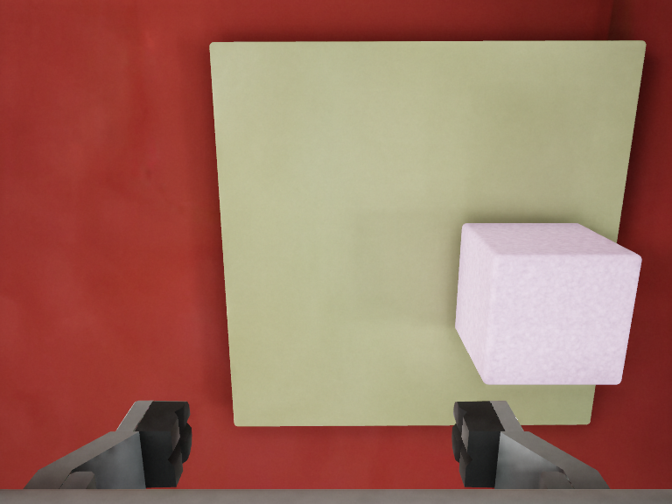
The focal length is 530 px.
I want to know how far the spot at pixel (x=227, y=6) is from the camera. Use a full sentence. Seen from the camera, the spot at pixel (x=227, y=6) lies at a depth of 256 millimeters.
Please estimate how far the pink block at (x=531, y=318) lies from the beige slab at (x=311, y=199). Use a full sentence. In the real scene, the pink block at (x=531, y=318) and the beige slab at (x=311, y=199) are separated by 116 millimeters, point to point.
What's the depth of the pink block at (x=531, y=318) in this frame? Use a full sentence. The depth at the pink block at (x=531, y=318) is 217 millimeters.
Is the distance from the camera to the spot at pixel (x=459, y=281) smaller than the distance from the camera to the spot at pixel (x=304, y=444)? Yes
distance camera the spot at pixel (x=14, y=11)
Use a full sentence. The camera's distance to the spot at pixel (x=14, y=11) comes out to 257 millimeters.
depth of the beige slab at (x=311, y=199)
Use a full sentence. The depth of the beige slab at (x=311, y=199) is 262 millimeters.
